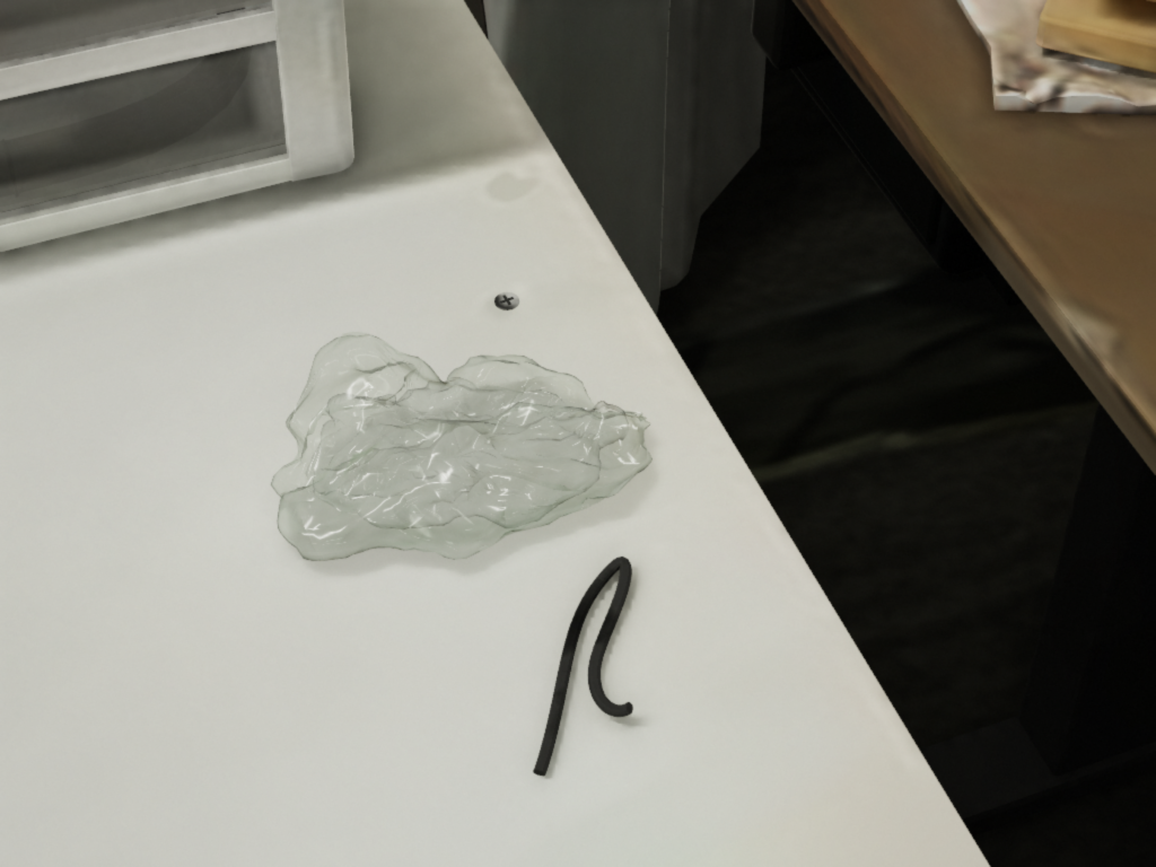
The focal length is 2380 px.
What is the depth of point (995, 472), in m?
1.710
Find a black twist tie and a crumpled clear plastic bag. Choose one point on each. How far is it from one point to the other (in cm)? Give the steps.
Black twist tie: pixel (543, 756), depth ≈ 56.8 cm
Crumpled clear plastic bag: pixel (431, 491), depth ≈ 60.6 cm
Offset in the image plane ≈ 6.9 cm
Depth offset = 60.6 − 56.8 = 3.8 cm
Total distance = √(offset in the image plane² + depth offset²) = √(6.9² + 3.8²) = 7.9 cm
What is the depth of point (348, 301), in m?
0.676
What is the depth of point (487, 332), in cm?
66.8
